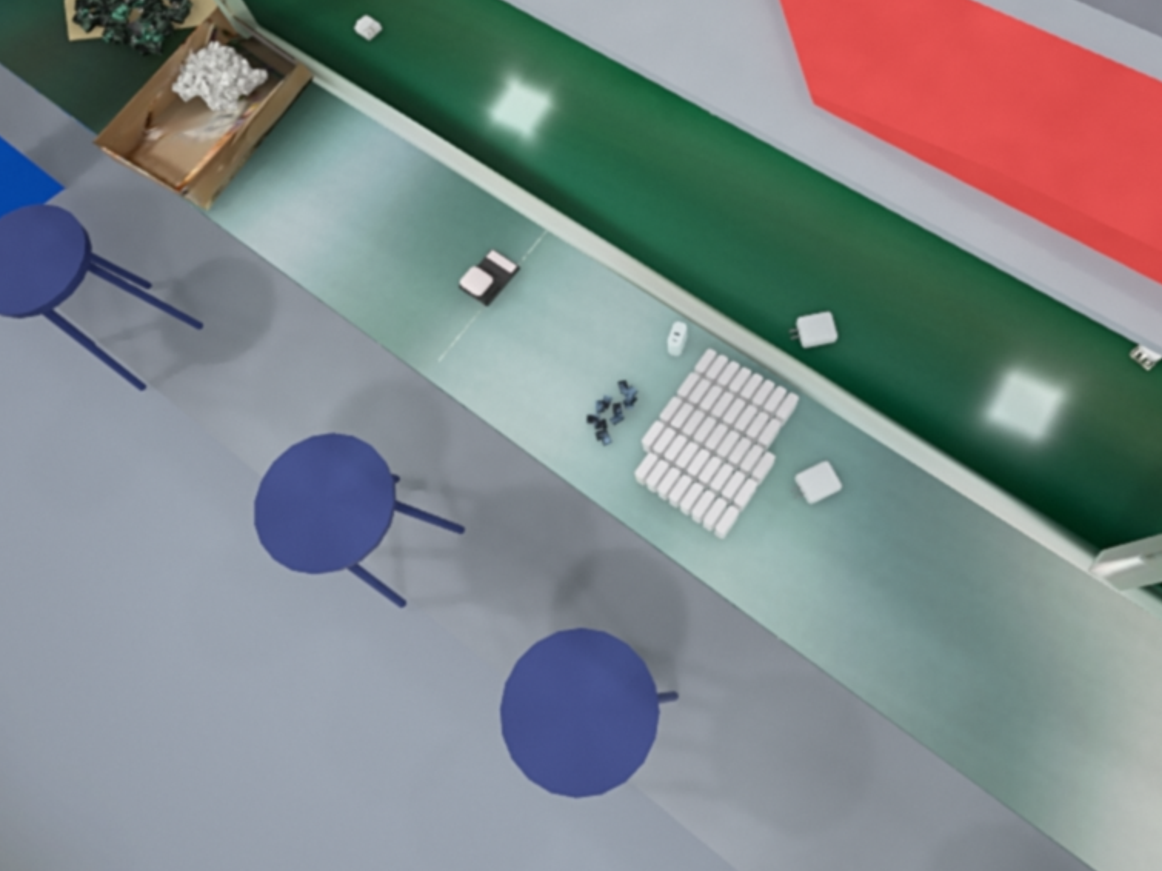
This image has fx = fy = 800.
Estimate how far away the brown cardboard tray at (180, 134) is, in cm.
174.0
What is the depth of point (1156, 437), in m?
1.297
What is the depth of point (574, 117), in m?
1.590
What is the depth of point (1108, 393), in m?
1.326
